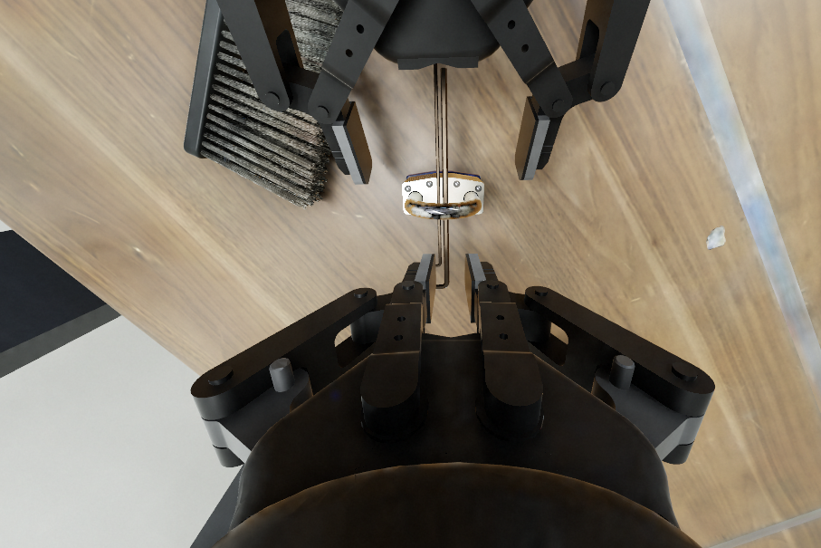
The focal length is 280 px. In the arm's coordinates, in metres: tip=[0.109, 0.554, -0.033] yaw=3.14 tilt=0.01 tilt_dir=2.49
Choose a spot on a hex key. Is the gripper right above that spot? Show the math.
Hex key: at (445, 168)
Spot straight below the gripper: (449, 238)
Offset right in the picture: about -0.001 m
Offset up in the picture: about 0.055 m
Picture right, in the arm's axes = (cos(yaw), sin(yaw)) = (cos(3.14), sin(3.14)) = (-1.000, 0.002)
Picture up, in the arm's axes = (-sin(yaw), cos(yaw)) = (-0.002, -1.000)
Move = offset right * picture right + offset up * picture up = -0.001 * (-1.000, 0.002) + 0.055 * (-0.002, -1.000) = (0.001, -0.055) m
Target = tip + move = (0.109, 0.554) + (0.001, -0.055) = (0.110, 0.499) m
Length of the move = sqrt(0.001^2 + (-0.055)^2) = 0.055 m
Lined up (within 0.02 m)? 0.055 >= 0.02, so no
